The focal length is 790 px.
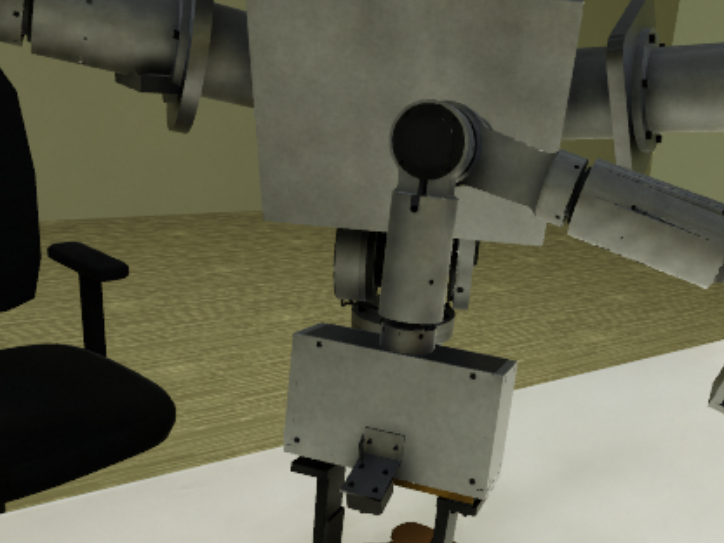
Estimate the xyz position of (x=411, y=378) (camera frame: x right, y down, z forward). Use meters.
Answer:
(0.031, 0.067, 0.494)

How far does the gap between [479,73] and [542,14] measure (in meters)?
0.07

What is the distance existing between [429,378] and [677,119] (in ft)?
1.33

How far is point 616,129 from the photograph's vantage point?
71.6cm

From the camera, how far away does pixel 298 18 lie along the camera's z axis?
27.94 inches

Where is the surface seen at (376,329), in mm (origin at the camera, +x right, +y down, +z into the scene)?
(18, 66, 899)

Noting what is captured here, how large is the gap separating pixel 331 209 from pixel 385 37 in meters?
0.18

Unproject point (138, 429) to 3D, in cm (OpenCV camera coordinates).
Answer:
(-36.4, 26.2, 135.6)

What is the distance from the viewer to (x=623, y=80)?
0.69m

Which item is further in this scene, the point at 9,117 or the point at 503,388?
the point at 9,117

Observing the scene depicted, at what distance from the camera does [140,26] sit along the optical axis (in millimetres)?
757

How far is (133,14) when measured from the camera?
2.475 ft

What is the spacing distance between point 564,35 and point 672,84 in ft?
0.39

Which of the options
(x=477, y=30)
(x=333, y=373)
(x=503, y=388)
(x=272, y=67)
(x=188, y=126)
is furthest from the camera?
(x=188, y=126)

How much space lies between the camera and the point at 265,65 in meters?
0.74

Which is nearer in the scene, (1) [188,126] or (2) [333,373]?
(2) [333,373]

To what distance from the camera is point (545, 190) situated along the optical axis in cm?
48.6

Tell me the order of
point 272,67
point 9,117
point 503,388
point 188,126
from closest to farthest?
point 503,388
point 272,67
point 188,126
point 9,117

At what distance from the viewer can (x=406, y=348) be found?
498 millimetres

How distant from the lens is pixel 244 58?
30.89 inches

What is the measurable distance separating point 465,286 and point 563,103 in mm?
245

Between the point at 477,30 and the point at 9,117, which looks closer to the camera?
the point at 477,30

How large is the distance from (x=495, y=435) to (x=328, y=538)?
148 mm
